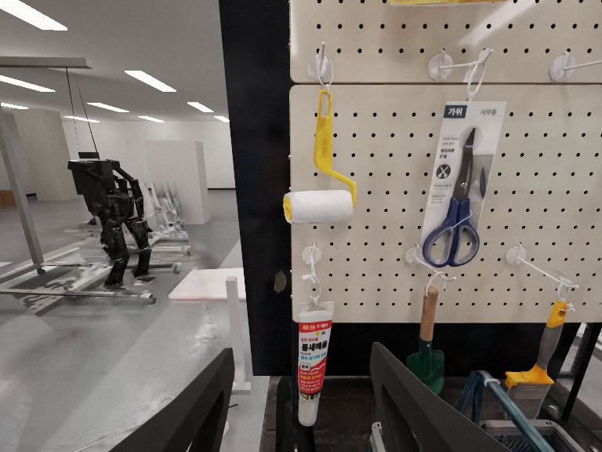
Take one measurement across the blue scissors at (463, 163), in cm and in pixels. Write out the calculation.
Real size ≈ 24.2 cm
Edge pixels: (444, 266), (483, 64)
Size in the image = √((483 − 444)² + (266 − 64)²) = 206 px
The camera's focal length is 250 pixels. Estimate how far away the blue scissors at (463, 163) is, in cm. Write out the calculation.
Distance from the camera = focal length × real size ÷ size in the image = 250 × 24.2 ÷ 206 = 29.4 cm
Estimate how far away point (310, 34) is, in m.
0.340
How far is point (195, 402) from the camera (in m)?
0.070
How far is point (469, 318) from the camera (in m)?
0.456
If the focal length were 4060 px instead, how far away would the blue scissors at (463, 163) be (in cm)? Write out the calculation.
Distance from the camera = focal length × real size ÷ size in the image = 4060 × 24.2 ÷ 206 = 477.0 cm
